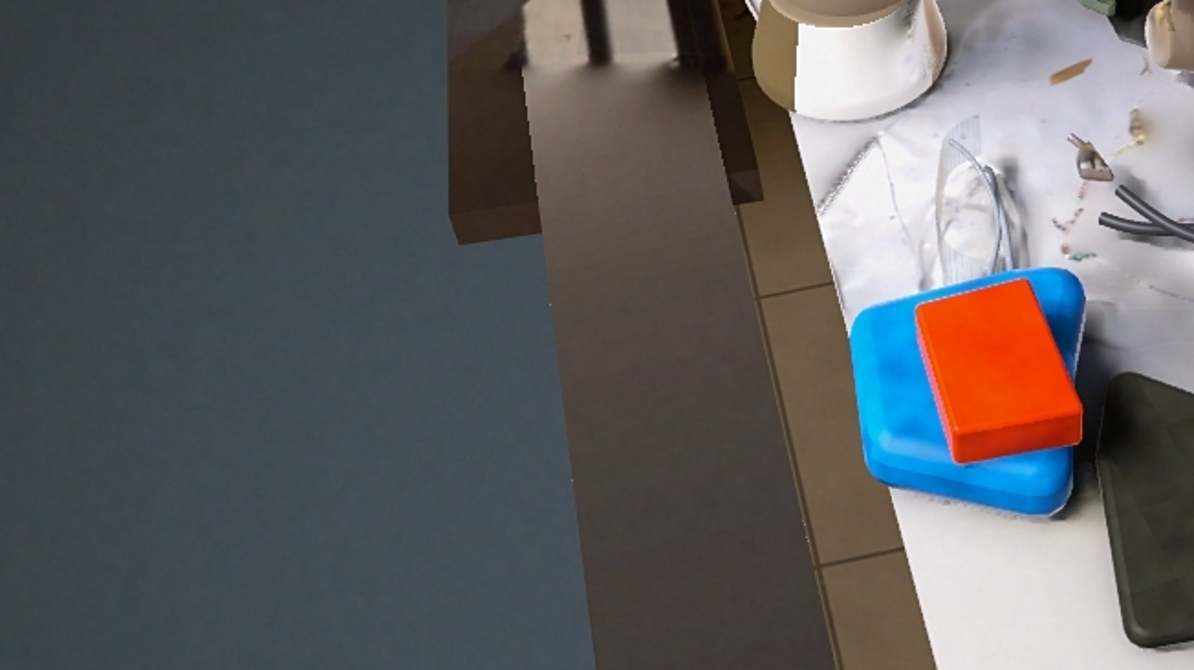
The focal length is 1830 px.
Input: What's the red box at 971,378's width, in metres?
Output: approximately 0.069 meters
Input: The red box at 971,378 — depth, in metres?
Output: approximately 0.941 meters
